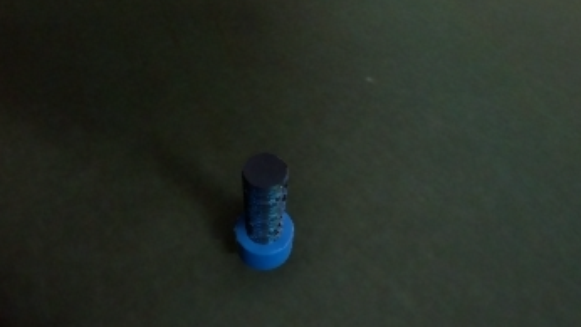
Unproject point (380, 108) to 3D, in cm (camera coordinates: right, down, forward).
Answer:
(2.8, -1.7, 12.3)

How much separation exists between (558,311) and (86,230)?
4.25 inches

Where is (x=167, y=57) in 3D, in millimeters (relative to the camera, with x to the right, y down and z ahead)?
(-40, -34, 131)

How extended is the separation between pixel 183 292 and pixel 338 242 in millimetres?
37

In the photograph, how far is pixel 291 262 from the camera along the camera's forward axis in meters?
0.090

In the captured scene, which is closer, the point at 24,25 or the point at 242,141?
the point at 242,141

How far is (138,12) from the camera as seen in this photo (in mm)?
146

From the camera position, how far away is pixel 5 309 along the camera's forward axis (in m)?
0.080

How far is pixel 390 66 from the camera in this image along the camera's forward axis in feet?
0.446

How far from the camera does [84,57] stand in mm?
129

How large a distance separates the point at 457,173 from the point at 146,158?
84mm

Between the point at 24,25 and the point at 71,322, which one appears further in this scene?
the point at 24,25

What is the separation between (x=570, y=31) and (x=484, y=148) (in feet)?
0.271

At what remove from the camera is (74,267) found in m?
0.086

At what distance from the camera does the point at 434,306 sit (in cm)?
8.5

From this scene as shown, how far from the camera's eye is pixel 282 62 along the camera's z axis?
0.134 metres

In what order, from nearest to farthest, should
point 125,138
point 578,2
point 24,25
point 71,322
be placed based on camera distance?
point 71,322 < point 125,138 < point 24,25 < point 578,2
